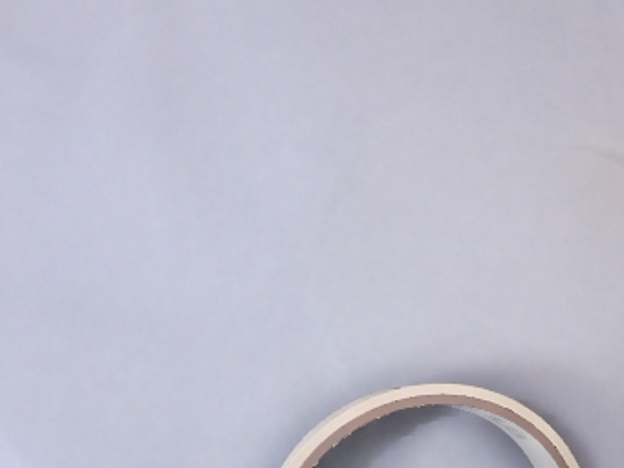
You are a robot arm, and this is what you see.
the surface at column 222, row 309 z distance from camera - 14.7 cm
the surface at column 220, row 459 z distance from camera - 13.7 cm
the surface at column 53, row 313 z distance from camera - 14.5 cm
